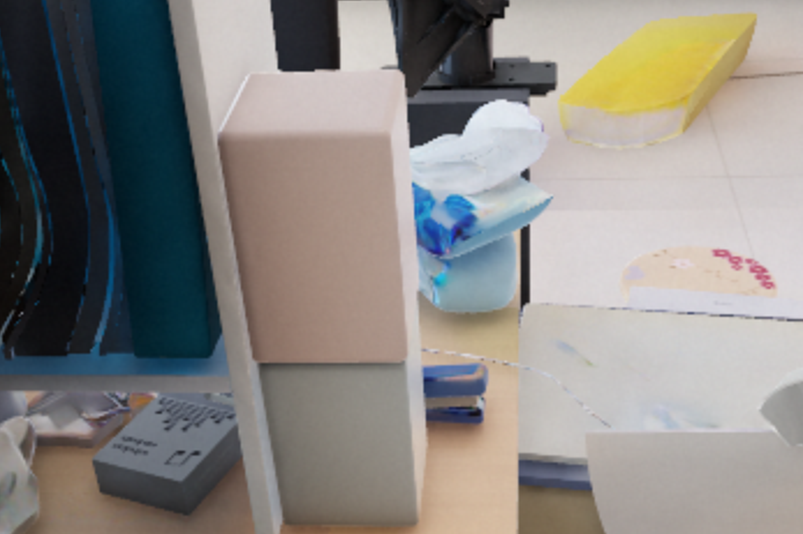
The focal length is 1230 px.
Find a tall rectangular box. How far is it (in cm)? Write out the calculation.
Position in the image: (318, 382)
Edges: (308, 72), (341, 527)
Size in the image = sqrt((341 - 308)^2 + (527 - 72)^2) = 456 px
Physical size: about 29.9 cm
Distance = focal length * physical size / size in the image = 1230 * 29.9 / 456 = 80.7 cm
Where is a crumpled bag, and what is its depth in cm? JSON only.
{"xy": [10, 512], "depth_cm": 83.6}
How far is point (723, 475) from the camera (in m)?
0.875
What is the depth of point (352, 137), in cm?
66.2
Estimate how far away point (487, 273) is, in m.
1.026
